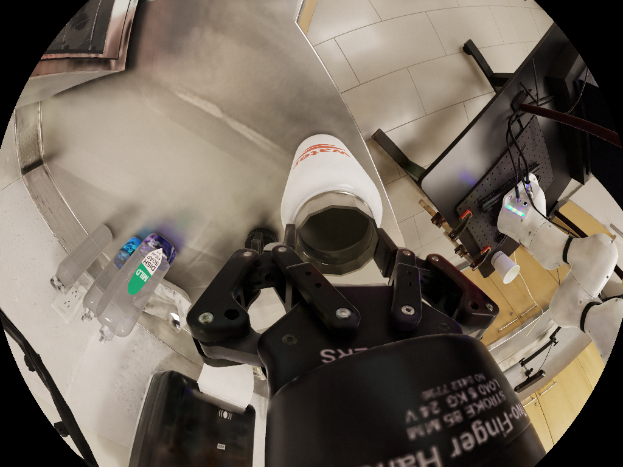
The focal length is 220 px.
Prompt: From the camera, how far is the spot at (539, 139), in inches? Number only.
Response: 15.7

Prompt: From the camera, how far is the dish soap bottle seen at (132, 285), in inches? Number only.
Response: 12.2

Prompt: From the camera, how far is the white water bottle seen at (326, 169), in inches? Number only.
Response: 6.4

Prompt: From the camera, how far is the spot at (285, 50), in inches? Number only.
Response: 10.3

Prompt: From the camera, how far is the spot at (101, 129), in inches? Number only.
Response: 11.2

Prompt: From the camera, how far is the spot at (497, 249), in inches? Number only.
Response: 25.2

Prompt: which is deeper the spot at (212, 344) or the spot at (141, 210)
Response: spot at (141, 210)

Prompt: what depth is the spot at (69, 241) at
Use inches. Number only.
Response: 13.7

